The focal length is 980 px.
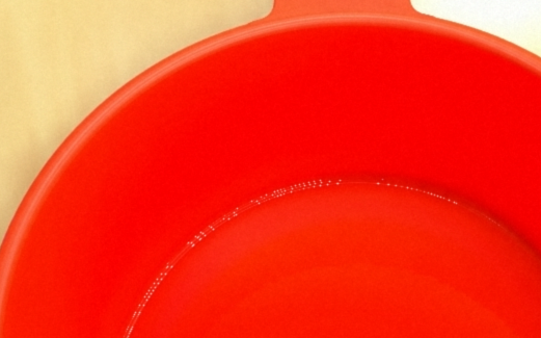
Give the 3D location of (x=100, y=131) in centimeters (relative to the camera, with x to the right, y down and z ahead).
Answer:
(-1.6, -0.4, 9.5)

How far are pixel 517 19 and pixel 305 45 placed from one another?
4.2 centimetres

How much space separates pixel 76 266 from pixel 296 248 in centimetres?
2.9

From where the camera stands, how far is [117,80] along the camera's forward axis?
0.432 ft

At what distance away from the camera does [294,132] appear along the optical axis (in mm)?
114

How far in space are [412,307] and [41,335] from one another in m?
0.043

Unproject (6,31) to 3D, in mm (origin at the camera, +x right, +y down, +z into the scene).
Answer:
(-35, -18, 135)

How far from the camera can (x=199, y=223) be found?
121mm

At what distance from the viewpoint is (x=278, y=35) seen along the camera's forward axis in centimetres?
9.8

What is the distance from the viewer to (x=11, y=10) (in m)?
0.135

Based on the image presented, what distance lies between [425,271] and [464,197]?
0.036ft

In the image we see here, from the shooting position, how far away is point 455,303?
0.374 feet

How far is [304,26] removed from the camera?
98mm

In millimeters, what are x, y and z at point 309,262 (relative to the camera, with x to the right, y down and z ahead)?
(5, 11, 118)

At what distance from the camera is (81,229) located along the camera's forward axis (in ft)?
0.327

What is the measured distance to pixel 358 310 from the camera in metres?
0.115
